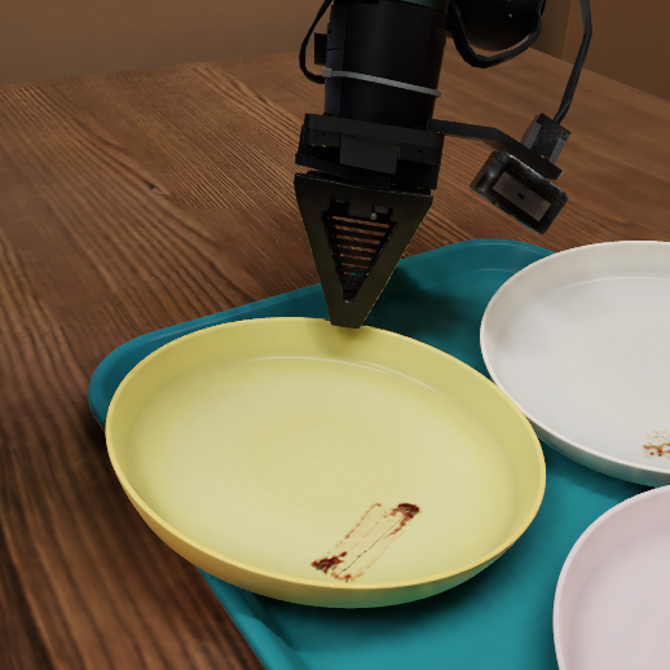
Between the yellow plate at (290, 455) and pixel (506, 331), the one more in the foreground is the yellow plate at (290, 455).
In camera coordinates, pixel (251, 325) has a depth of 43.8 centimetres.
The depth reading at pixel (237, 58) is 92.9 centimetres.
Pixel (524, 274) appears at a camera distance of 49.1 centimetres.
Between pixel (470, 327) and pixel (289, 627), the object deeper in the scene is pixel (470, 327).
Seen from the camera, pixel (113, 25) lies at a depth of 84.9 centimetres.
